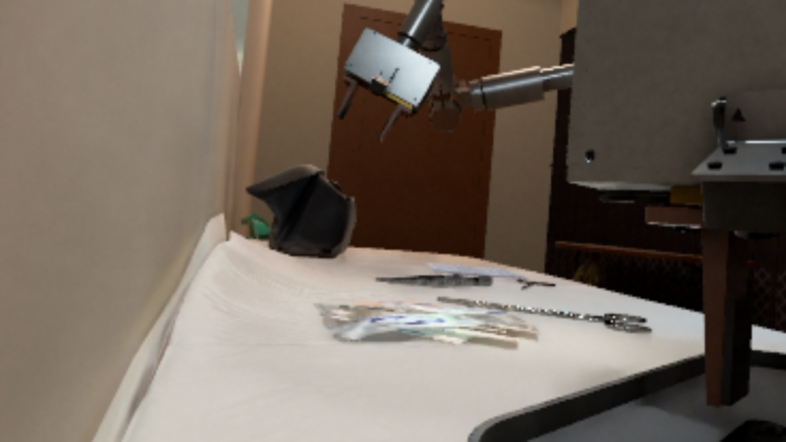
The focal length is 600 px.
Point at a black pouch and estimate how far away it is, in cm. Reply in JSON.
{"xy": [317, 199], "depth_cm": 84.4}
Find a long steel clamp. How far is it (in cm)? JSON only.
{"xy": [611, 325], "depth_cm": 42.2}
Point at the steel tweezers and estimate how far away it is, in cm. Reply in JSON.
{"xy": [451, 285], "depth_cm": 61.0}
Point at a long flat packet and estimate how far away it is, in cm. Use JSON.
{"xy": [385, 323], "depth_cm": 32.5}
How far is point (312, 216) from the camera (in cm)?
83.6
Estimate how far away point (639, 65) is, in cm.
22.5
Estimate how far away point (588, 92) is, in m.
0.24
